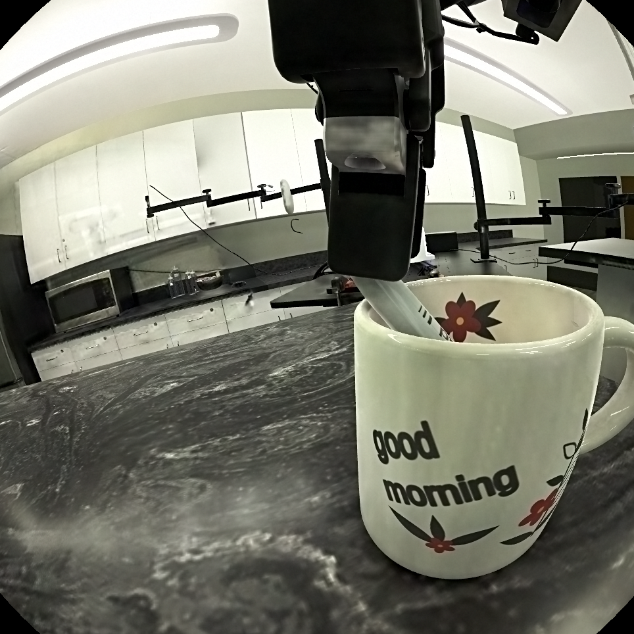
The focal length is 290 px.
Say how far the point at 281,479 is from the white mug @ 444,440.
=> Somewhere around 13 cm.
camera to the point at 208,299 distance pls
=> 177 cm.
How far are the point at 219,583 and the point at 242,456 from each other?
=> Around 10 cm.
Is it the case that the point at 242,456 is closer to the camera than the point at 389,272? True or false?
=> false
please estimate depth for the point at 113,527
=> Roughly 11 cm from the viewpoint.
Work out how far the white mug @ 444,440 is from the camera's viewpoint.
=> It's roughly 6 cm from the lens.
